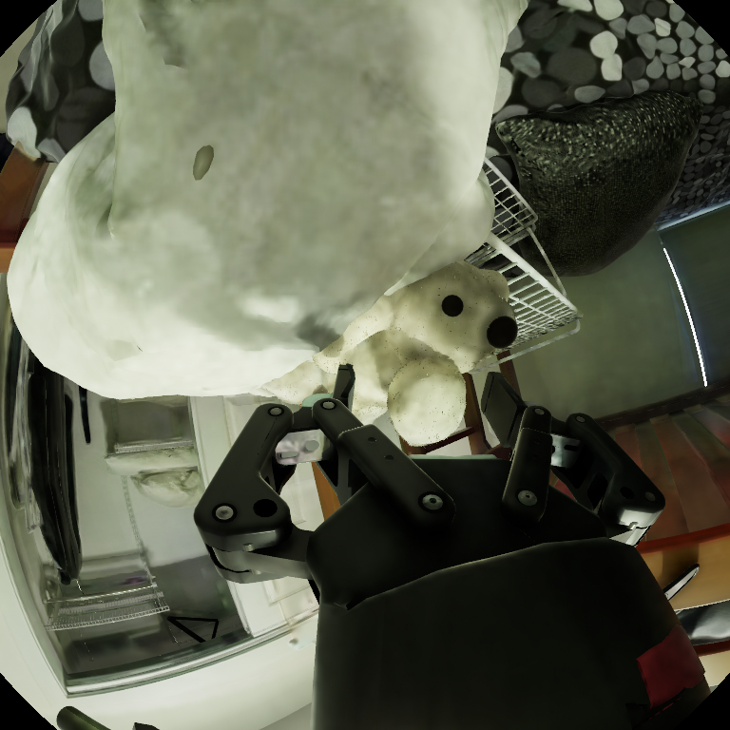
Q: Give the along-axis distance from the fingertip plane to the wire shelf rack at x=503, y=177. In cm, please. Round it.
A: 28 centimeters.
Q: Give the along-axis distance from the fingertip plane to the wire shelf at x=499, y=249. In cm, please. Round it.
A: 3 centimeters.
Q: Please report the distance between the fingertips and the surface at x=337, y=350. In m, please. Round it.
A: 0.05 meters.
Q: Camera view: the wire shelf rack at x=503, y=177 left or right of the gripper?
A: Right.
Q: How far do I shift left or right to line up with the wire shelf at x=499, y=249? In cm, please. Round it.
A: Right: 5 centimeters.
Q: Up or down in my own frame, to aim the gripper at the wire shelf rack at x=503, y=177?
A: Up.
